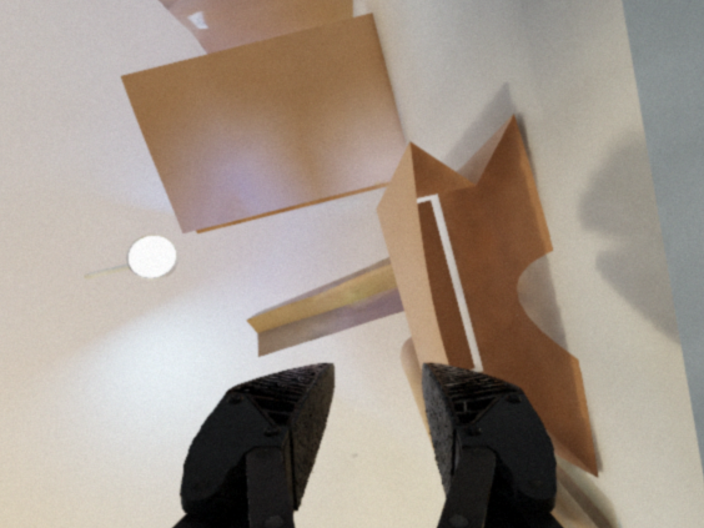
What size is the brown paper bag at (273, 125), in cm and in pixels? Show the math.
Actual size ≈ 33.1 cm
Endpoints: (151, 156), (393, 96)
Size in the image = sqrt((393 - 151)^2 + (156 - 96)^2) = 249 px
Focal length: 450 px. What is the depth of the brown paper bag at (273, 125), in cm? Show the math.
Depth = focal length * actual size / size in the image = 450 * 33.1 / 249 = 59.8 cm
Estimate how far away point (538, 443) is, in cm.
11.2
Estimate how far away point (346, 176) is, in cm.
61.0
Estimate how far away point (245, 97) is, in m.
0.583
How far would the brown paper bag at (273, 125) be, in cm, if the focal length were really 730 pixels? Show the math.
Depth = focal length * actual size / size in the image = 730 * 33.1 / 249 = 97.0 cm
